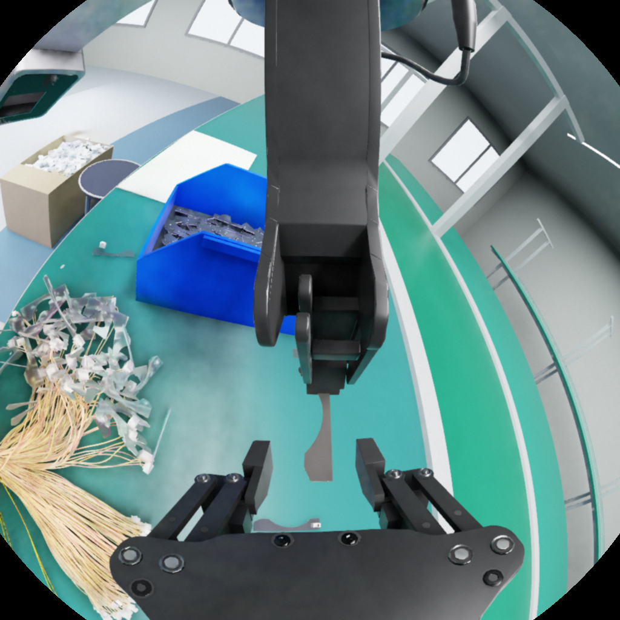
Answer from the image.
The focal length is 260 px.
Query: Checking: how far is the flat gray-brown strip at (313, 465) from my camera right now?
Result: about 86 mm
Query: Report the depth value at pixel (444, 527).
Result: about 208 mm
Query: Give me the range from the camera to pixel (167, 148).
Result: about 357 mm
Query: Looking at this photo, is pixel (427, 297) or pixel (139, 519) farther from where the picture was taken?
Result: pixel (427, 297)
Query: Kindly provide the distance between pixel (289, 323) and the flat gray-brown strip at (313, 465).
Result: about 178 mm
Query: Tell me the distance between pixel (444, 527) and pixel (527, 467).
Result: about 397 mm
